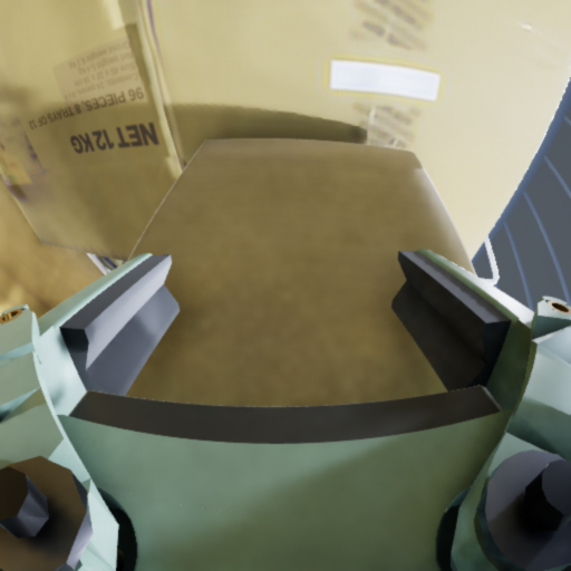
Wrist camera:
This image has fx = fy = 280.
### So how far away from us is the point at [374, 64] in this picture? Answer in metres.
roughly 0.161 m

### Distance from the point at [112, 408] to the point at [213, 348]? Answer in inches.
roughly 2.9 in

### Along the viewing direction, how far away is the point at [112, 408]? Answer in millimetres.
roughly 27 mm

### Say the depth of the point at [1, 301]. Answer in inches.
roughly 13.4 in

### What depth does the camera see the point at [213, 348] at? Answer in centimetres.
roughly 9.9 cm

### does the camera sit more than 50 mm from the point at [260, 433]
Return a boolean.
false

